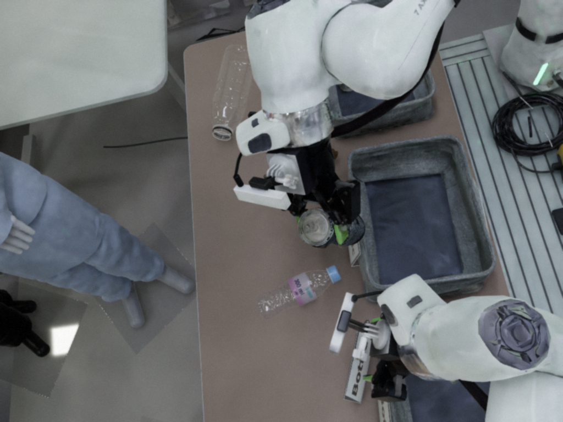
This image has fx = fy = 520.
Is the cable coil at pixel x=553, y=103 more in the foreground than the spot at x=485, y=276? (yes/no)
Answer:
no
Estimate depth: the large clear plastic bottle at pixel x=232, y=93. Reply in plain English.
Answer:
The distance from the camera to the large clear plastic bottle at pixel x=232, y=93 is 1156 millimeters.
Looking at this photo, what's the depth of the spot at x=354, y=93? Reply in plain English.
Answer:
The z-distance from the camera to the spot at x=354, y=93 is 1160 millimeters.
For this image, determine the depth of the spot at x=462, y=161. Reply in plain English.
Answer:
In this image, the depth of the spot at x=462, y=161 is roughly 978 millimeters.
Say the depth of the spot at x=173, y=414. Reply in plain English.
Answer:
Seen from the camera, the spot at x=173, y=414 lies at a depth of 1875 millimeters.
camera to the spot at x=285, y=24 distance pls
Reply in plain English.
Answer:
The z-distance from the camera to the spot at x=285, y=24 is 586 millimeters.
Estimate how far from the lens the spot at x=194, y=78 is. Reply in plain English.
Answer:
The camera sees the spot at x=194, y=78 at a depth of 1289 millimeters.
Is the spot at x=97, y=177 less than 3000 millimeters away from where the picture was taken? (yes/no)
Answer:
yes
